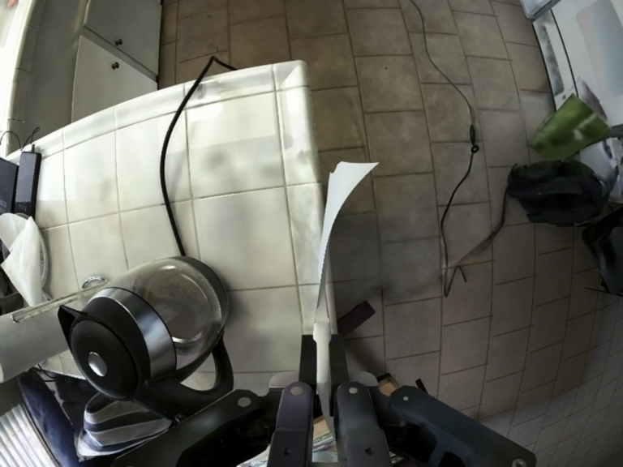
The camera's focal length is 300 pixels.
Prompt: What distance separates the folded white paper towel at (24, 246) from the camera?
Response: around 0.450 meters

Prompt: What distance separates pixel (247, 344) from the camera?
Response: around 0.484 meters

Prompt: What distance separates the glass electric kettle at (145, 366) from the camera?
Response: around 0.249 meters

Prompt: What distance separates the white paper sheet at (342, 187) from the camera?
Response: around 0.185 meters

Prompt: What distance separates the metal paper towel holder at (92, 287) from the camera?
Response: around 0.432 meters

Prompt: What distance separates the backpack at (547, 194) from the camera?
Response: around 1.024 meters

